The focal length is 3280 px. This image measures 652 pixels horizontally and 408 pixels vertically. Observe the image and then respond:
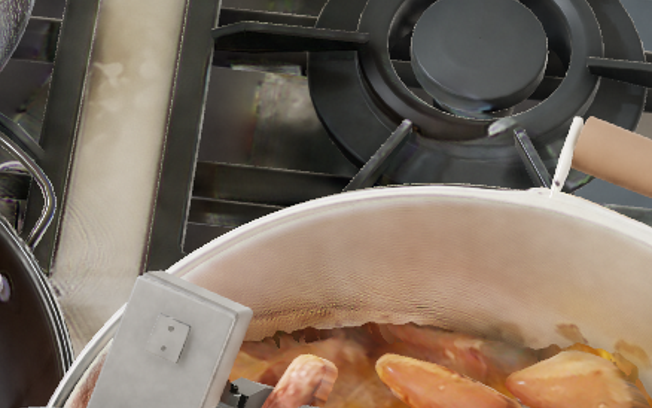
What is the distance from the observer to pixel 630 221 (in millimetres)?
1484

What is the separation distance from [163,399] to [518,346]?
13.33 inches

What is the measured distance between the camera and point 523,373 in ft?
5.026

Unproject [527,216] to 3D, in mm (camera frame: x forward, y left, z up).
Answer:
(1493, -92, -6)

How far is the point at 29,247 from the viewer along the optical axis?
152.1 cm

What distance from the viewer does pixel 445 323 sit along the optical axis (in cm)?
155.2

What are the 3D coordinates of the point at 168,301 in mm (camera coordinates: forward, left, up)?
(1253, 60, -37)

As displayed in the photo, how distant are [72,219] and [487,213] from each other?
26.1cm

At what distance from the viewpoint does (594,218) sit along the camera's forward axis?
148.3cm

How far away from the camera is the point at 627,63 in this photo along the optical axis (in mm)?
1701

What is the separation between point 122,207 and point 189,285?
398 mm

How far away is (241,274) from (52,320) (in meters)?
0.089

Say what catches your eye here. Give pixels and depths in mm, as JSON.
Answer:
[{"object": "black burner grate", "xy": [179, 154], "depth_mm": 1677}]

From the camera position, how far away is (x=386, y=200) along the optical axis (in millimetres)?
1488

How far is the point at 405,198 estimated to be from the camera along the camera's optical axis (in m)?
1.489
